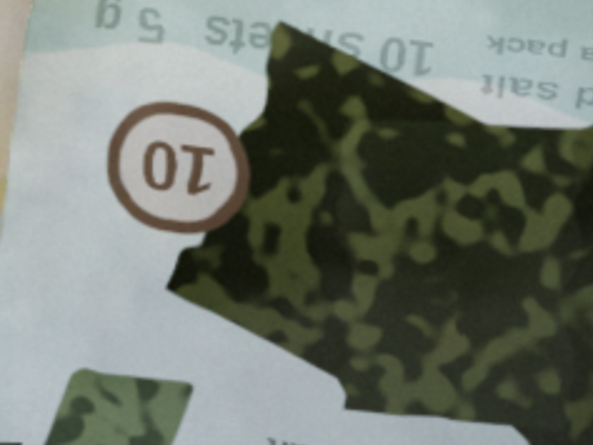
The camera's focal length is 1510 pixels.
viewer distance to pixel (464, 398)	17 cm
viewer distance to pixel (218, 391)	17 cm
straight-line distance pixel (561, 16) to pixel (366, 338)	4 cm
